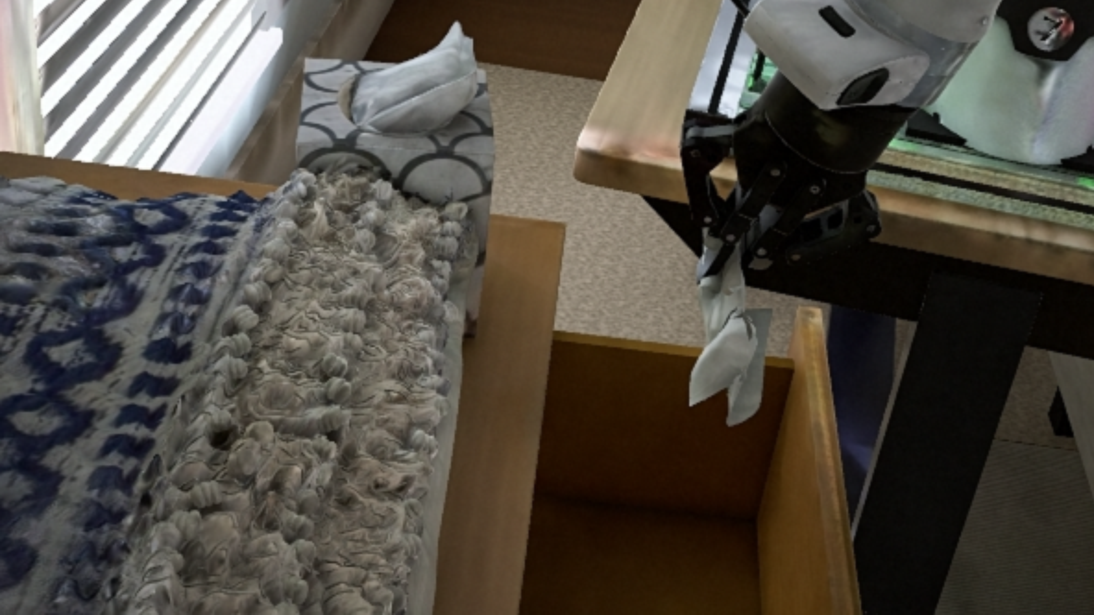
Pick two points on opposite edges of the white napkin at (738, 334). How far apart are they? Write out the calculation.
Real span ≈ 3.7 cm
Edge pixels: (706, 331), (768, 337)
Apparent span = √((768 − 706)² + (337 − 331)²) = 62 px
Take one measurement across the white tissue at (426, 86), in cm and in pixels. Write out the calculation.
Real span ≈ 8.1 cm
Edge pixels: (361, 125), (474, 58)
Apparent span = √((474 − 361)² + (125 − 58)²) = 131 px
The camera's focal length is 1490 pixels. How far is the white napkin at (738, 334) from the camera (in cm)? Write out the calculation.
Depth = focal length × real span / apparent span = 1490 × 3.7 / 62 = 88.9 cm
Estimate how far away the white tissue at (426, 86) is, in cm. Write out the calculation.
Depth = focal length × real span / apparent span = 1490 × 8.1 / 131 = 92.1 cm
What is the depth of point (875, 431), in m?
1.943
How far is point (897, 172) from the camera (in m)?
1.166
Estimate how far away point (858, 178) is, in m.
0.836
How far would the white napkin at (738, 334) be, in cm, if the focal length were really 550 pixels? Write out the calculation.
Depth = focal length × real span / apparent span = 550 × 3.7 / 62 = 32.8 cm
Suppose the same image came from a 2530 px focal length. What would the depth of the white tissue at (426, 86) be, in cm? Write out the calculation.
Depth = focal length × real span / apparent span = 2530 × 8.1 / 131 = 156.4 cm
